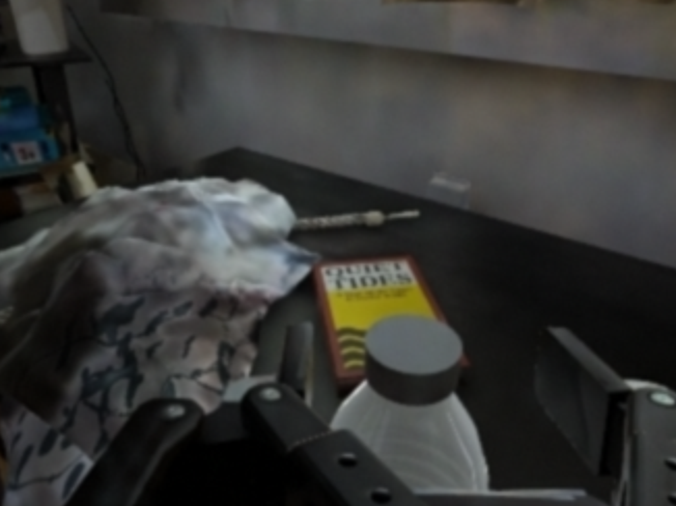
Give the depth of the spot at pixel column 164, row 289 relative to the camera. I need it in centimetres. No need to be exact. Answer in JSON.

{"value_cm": 47}

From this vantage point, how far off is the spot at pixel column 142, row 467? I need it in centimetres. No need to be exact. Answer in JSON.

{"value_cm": 9}

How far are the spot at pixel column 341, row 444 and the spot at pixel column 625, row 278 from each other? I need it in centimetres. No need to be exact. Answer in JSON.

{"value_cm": 59}

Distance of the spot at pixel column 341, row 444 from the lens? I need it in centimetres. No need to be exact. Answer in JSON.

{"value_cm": 9}

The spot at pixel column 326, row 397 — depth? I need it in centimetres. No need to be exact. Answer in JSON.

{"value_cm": 43}

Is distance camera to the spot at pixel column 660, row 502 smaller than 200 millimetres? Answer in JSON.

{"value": true}

